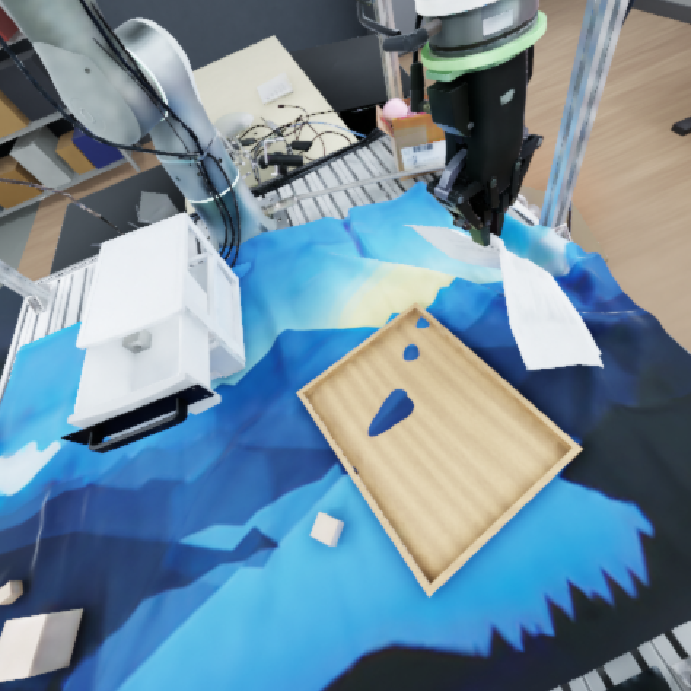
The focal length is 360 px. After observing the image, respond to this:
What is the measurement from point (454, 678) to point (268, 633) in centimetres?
22.1

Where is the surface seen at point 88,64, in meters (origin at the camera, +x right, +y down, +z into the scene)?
(-0.341, -0.378, 0.440)

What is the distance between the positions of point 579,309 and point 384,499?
0.428 metres

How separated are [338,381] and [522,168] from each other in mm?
413

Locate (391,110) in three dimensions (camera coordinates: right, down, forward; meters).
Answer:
(0.098, -0.507, 0.701)

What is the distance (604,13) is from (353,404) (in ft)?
1.923

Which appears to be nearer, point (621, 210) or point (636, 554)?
point (636, 554)

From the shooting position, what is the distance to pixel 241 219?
2.481 feet

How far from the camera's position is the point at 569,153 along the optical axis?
0.495m

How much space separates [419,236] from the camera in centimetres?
73.7

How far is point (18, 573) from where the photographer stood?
2.033 ft

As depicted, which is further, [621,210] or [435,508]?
[621,210]

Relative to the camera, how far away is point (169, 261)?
58.4 centimetres

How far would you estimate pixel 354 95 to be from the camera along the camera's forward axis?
167.1 centimetres

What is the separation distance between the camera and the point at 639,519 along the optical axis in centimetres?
45.1

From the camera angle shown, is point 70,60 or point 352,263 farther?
point 352,263

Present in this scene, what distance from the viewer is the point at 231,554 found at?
21.79 inches
